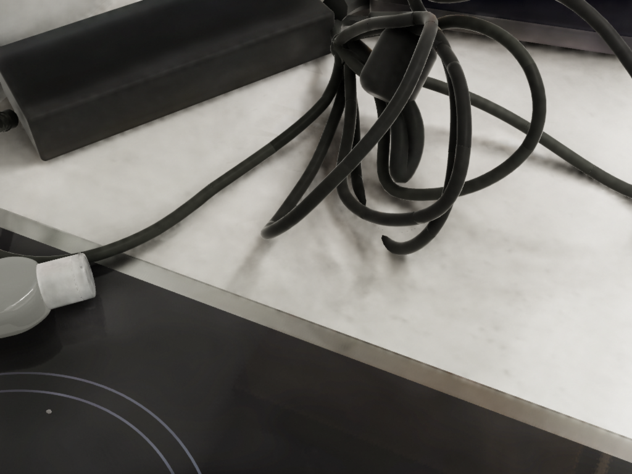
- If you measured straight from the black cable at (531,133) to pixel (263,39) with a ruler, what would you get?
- 163 mm.
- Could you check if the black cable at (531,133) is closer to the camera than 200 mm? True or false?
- False.
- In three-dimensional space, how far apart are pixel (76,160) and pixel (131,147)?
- 28 mm.
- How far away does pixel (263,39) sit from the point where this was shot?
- 491 mm.
